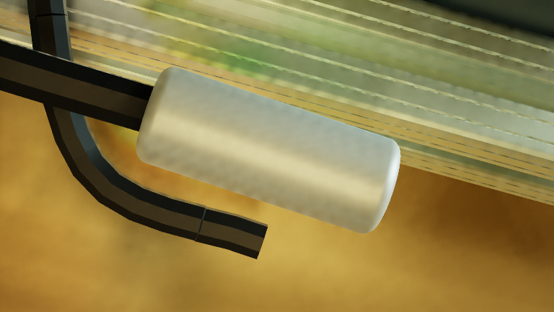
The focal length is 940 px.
Please tell me the depth of the surface at [491, 14] as seen from the camera. A rough figure will do. 27 centimetres
Please tell me the depth of the surface at [494, 120] as seen from the camera. A rough figure will do. 26 centimetres
Please tell me the depth of the surface at [22, 94] as seen from the camera. A rough figure will do. 20 centimetres
